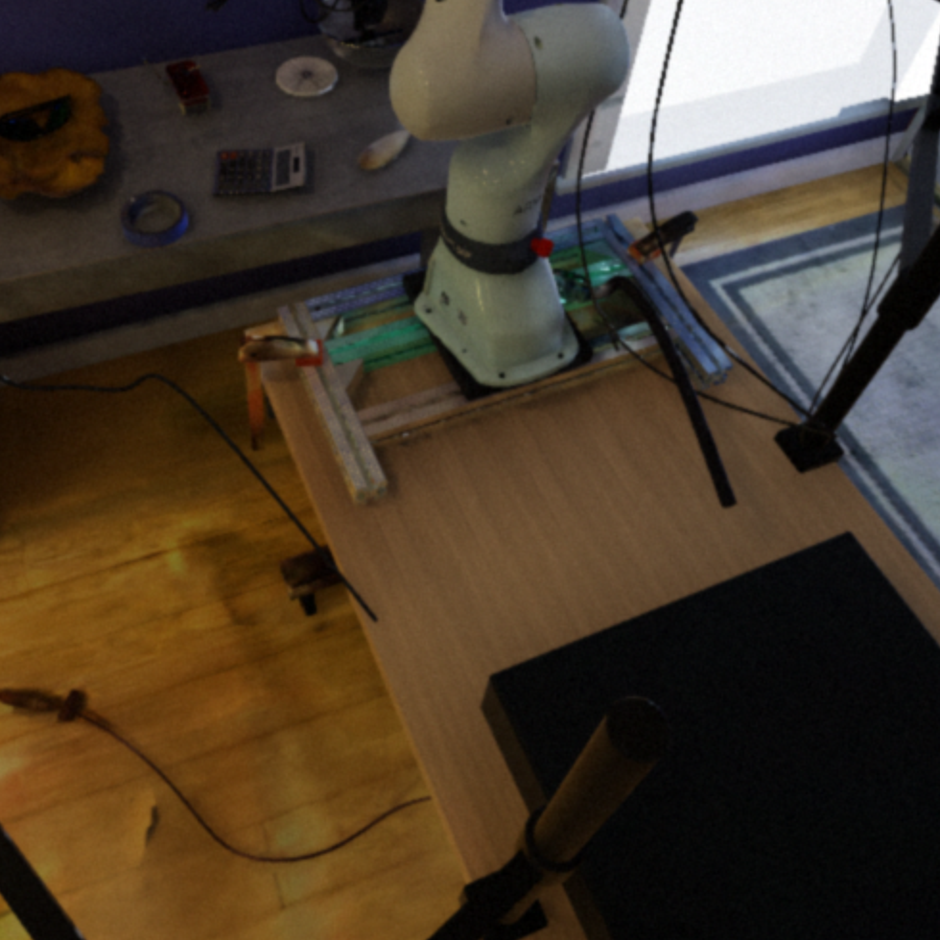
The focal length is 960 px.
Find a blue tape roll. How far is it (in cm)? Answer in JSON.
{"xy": [181, 221], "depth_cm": 139.5}
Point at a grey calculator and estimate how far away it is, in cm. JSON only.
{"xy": [238, 169], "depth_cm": 147.9}
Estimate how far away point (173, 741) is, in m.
1.705
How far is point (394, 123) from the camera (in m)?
1.572
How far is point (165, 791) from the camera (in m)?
1.654
